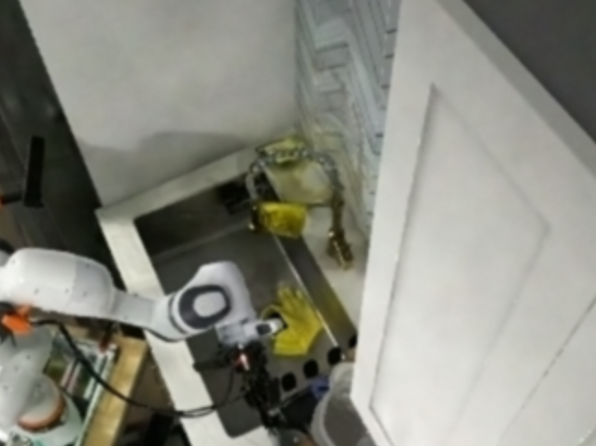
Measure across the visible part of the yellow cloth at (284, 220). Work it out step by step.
Actual span ≈ 10.0 cm
Edges: (264, 219), (305, 221)
Apparent span = √((305 - 264)² + (221 - 219)²) = 41 px
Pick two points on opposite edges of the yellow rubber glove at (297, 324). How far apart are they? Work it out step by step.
Actual span ≈ 17.5 cm
Edges: (295, 297), (300, 355)
Apparent span = √((300 - 295)² + (355 - 297)²) = 58 px
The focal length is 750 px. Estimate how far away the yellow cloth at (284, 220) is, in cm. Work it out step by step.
Distance = focal length · actual span / apparent span = 750 · 10.0 / 41 = 182.9 cm
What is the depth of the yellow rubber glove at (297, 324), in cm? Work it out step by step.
Distance = focal length · actual span / apparent span = 750 · 17.5 / 58 = 226.3 cm
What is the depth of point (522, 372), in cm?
69.3
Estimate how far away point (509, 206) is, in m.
0.614
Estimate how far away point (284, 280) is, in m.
2.238
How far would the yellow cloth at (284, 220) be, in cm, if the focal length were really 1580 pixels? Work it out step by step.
Distance = focal length · actual span / apparent span = 1580 · 10.0 / 41 = 385.4 cm
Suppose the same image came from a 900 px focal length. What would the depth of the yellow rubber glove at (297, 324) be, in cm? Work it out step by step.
Distance = focal length · actual span / apparent span = 900 · 17.5 / 58 = 271.6 cm
